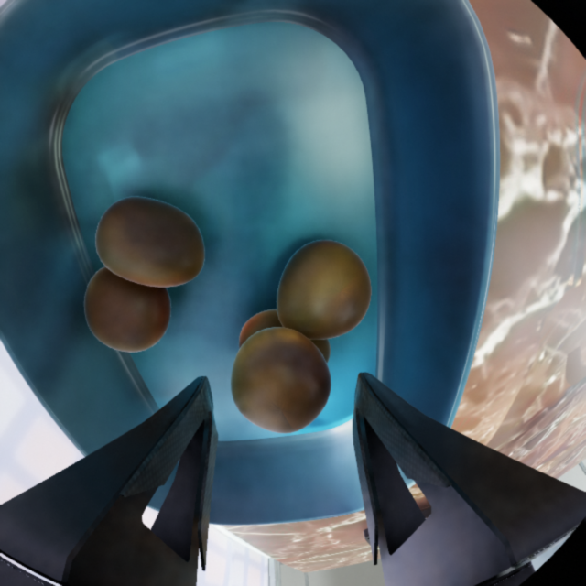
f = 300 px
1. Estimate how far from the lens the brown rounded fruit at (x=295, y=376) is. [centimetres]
9.1
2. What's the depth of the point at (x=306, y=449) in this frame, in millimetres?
172
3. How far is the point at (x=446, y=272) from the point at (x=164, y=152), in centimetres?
10.9
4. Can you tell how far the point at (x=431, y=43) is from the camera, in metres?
0.058
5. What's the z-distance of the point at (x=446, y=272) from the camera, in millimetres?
89
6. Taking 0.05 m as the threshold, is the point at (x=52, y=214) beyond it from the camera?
yep
